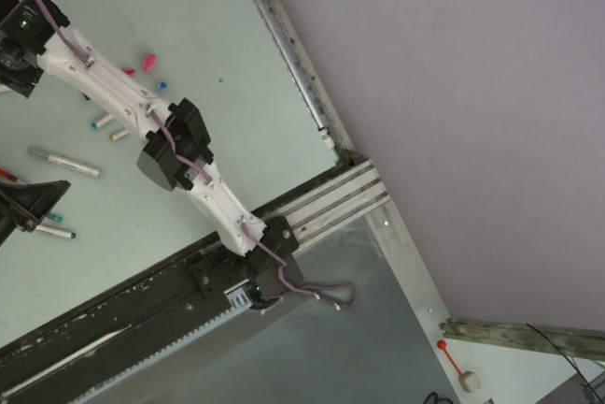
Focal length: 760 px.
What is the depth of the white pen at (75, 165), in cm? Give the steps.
Actual size ≈ 9.3 cm
Edges: (48, 156), (101, 174)
Size in the image = √((101 − 48)² + (174 − 156)²) = 56 px
Distance from the camera = focal length × actual size ÷ size in the image = 760 × 9.3 ÷ 56 = 126.2 cm
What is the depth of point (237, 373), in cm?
135.5
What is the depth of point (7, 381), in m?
1.246
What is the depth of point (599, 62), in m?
0.873
